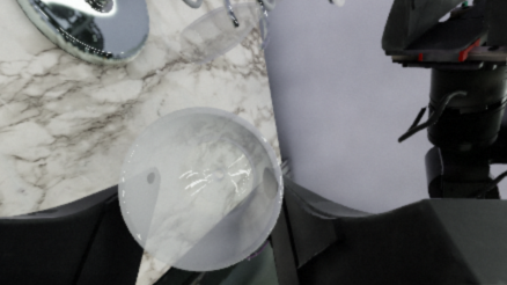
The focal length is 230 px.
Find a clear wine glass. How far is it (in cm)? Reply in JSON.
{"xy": [176, 170], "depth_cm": 14.8}
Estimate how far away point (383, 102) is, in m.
0.574
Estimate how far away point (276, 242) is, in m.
0.121
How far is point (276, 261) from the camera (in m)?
0.122
